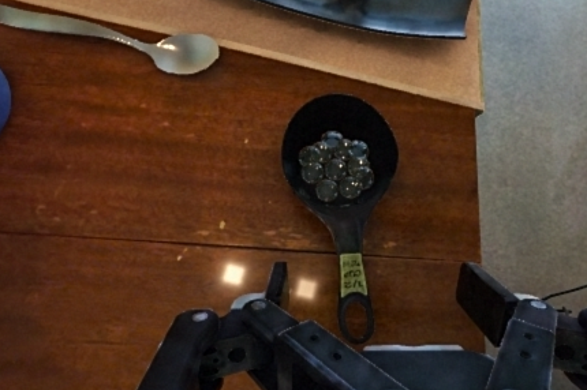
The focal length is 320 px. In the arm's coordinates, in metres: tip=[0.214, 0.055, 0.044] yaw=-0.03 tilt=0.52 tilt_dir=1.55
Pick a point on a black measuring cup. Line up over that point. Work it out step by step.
Black measuring cup: pixel (350, 239)
Where the gripper would land: (359, 272)
Offset right in the image ≈ -0.006 m
Offset up in the image ≈ 0.021 m
Image right, in the arm's axes = (cos(yaw), sin(yaw)) = (cos(-0.03), sin(-0.03)) = (1.000, -0.030)
Image up, in the arm's axes = (-sin(yaw), cos(yaw)) = (0.030, 1.000)
Move = offset right * image right + offset up * image up = -0.006 * (1.000, -0.030) + 0.021 * (0.030, 1.000) = (-0.005, 0.021) m
Goal = tip + move = (0.214, 0.055) + (-0.005, 0.021) = (0.209, 0.076) m
Distance to move = sqrt((-0.005)^2 + 0.021^2) = 0.022 m
Lined up to begin with (within 0.02 m)? 0.022 >= 0.02, so no
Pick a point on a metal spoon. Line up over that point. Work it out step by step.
Metal spoon: pixel (195, 60)
Where the gripper would land: (359, 272)
Offset right in the image ≈ -0.129 m
Offset up in the image ≈ 0.179 m
Image right, in the arm's axes = (cos(yaw), sin(yaw)) = (cos(-0.03), sin(-0.03)) = (1.000, -0.030)
Image up, in the arm's axes = (-sin(yaw), cos(yaw)) = (0.030, 1.000)
Move = offset right * image right + offset up * image up = -0.129 * (1.000, -0.030) + 0.179 * (0.030, 1.000) = (-0.124, 0.183) m
Goal = tip + move = (0.214, 0.055) + (-0.124, 0.183) = (0.090, 0.238) m
Distance to move = sqrt((-0.124)^2 + 0.183^2) = 0.221 m
Lined up to begin with (within 0.02 m)? 0.221 >= 0.02, so no
